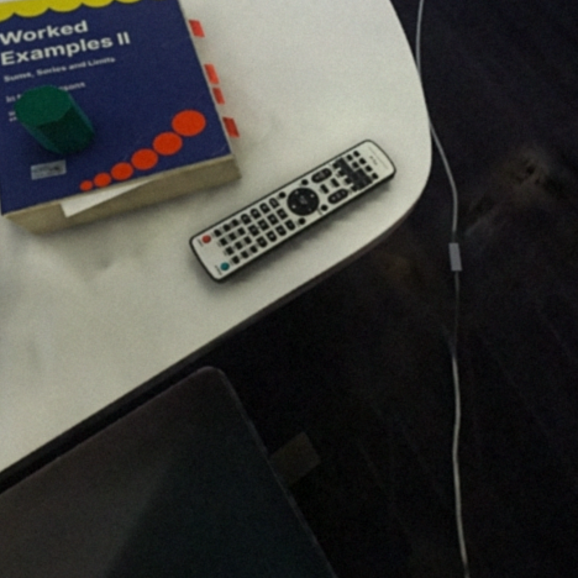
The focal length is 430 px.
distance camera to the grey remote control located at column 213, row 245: 0.396 m.
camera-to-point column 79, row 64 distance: 0.430 m.
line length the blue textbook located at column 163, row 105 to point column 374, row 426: 0.897 m.
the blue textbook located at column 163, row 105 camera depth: 0.413 m.
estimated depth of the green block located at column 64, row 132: 0.378 m.
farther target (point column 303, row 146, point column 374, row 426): Point column 374, row 426.
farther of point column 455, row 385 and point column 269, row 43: Point column 455, row 385.
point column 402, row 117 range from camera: 0.443 m.
